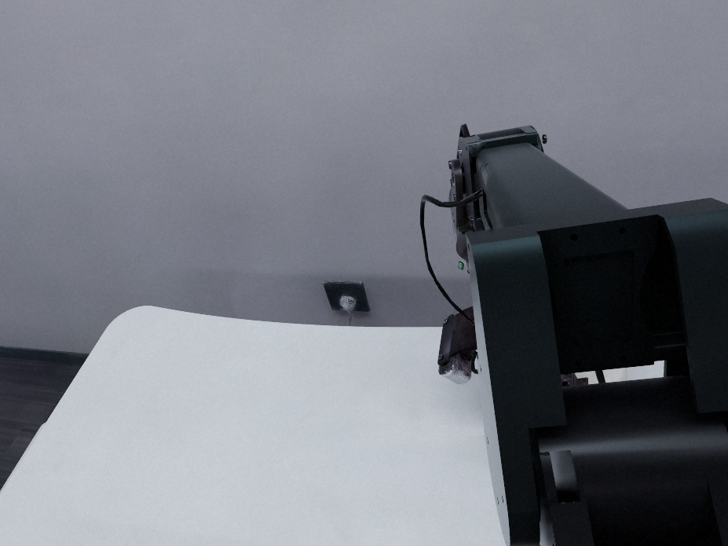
**Question:** The point at column 609, row 496 — depth? Roughly is fine.
**Answer:** About 0.19 m from the camera.

**Question:** Which of the point at column 209, row 317 and the point at column 580, row 202 is at the front, depth-wise?
**Answer:** Looks like the point at column 580, row 202.

**Question:** Distance of the point at column 649, row 76 from the lens? Roughly is fine.
**Answer:** Roughly 0.77 m.

